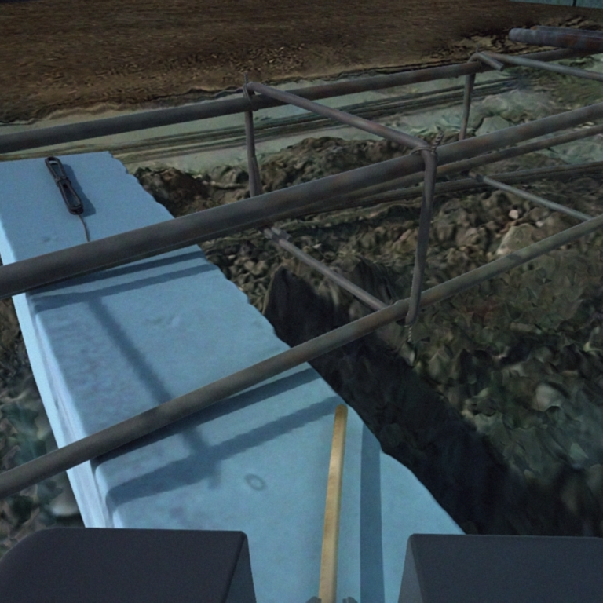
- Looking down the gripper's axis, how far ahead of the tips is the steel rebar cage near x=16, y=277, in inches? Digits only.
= 1.6
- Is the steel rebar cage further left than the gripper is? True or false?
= true
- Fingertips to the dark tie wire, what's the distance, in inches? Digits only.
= 15.3
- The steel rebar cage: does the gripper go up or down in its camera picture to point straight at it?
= up
